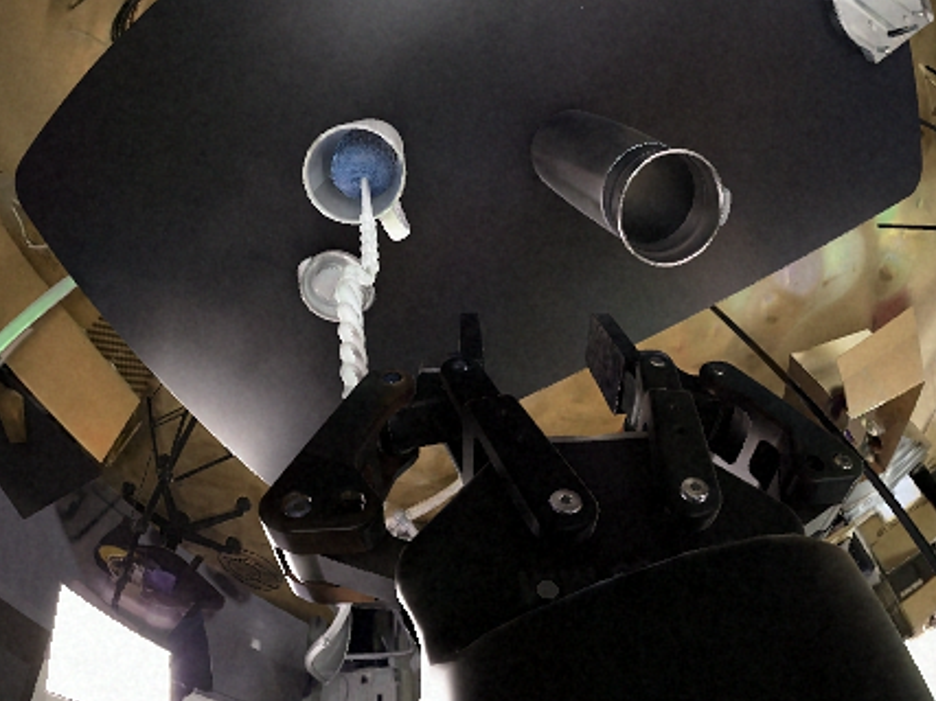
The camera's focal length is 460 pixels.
the silver cup at pixel <682, 196> side relative to gripper (left/right): right
the bottle brush at pixel <364, 167> left/right of gripper: left
end effector proximity winner the spot at <531, 296> vs the white mug at pixel <318, 185>: white mug at pixel <318, 185>
required lateral move for the spot at <682, 119>: right
the spot at <430, 283> left-right offset from the jaws (cm; positive means right): -5
the silver cup at pixel <682, 196> above/below tool axis (wrist cam) (cm; count down as positive): -3
